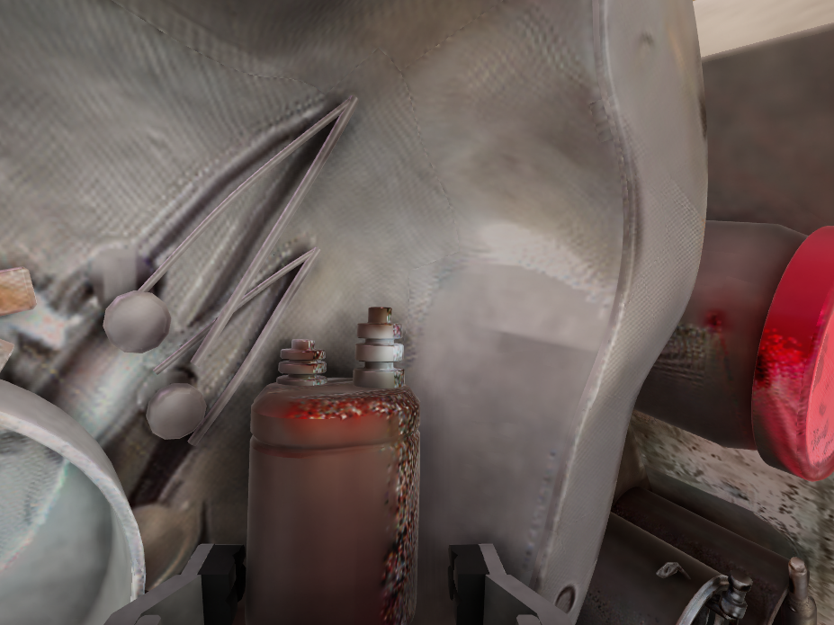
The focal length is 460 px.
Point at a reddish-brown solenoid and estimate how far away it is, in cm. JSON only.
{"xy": [331, 448], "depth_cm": 13.6}
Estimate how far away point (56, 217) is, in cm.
13.6
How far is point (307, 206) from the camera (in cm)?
17.1
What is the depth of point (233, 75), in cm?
13.9
